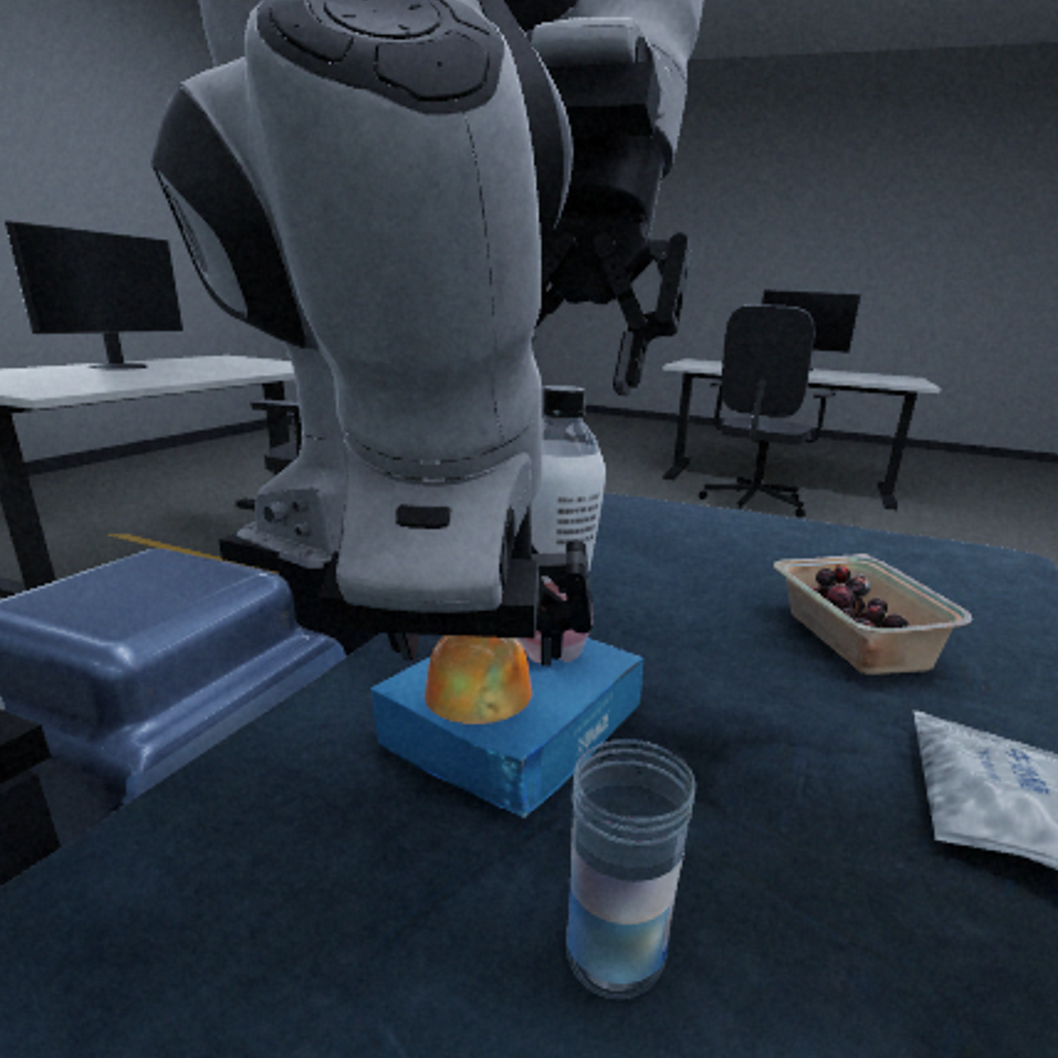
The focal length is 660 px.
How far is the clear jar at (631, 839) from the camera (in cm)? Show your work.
True span ≈ 12.2 cm
Edges: (625, 998), (635, 739)
Span in the image = √((635 - 625)² + (998 - 739)²) = 259 px
Depth = focal length × true span / span in the image = 660 × 12.2 / 259 = 31.1 cm
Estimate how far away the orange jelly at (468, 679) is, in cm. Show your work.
True span ≈ 7.0 cm
Edges: (425, 679), (528, 679)
Span in the image = 528 - 425 = 103 px
Depth = focal length × true span / span in the image = 660 × 7.0 / 103 = 44.9 cm
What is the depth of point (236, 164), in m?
0.23
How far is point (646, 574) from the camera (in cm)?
84.5
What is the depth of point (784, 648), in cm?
67.8
